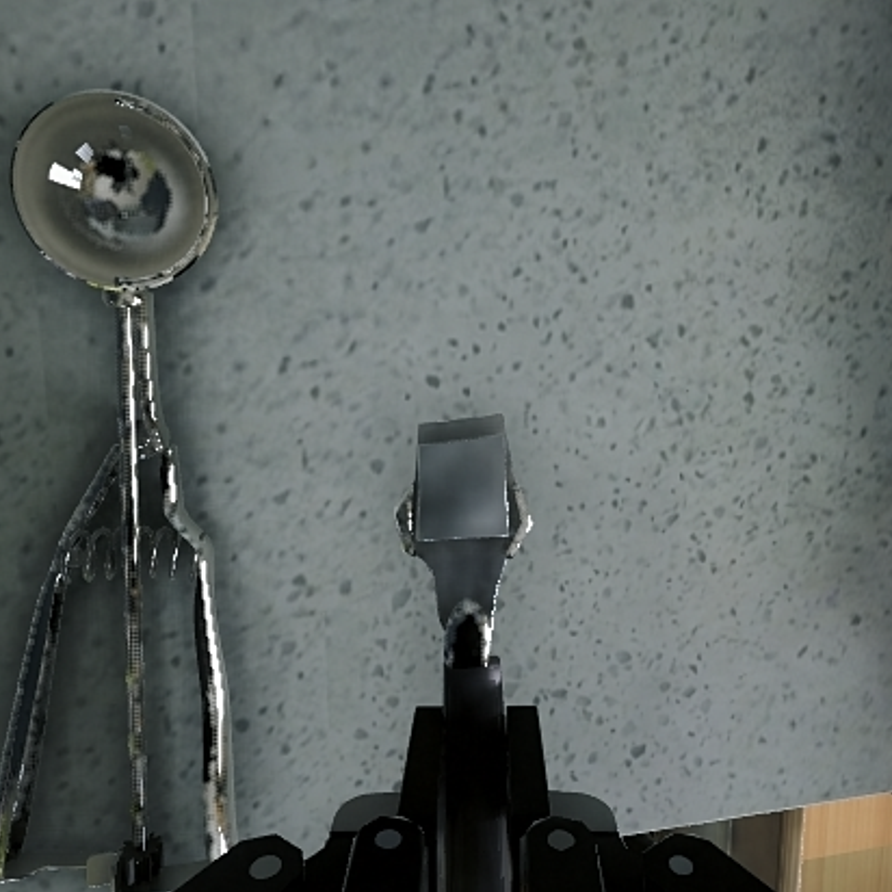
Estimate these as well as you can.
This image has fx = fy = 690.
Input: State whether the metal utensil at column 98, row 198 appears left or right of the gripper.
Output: Left.
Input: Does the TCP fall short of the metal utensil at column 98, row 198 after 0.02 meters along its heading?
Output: Yes.
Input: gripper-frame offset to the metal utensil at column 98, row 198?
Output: Left by 0.092 meters, up by 0.125 meters and forward by 0.032 meters.
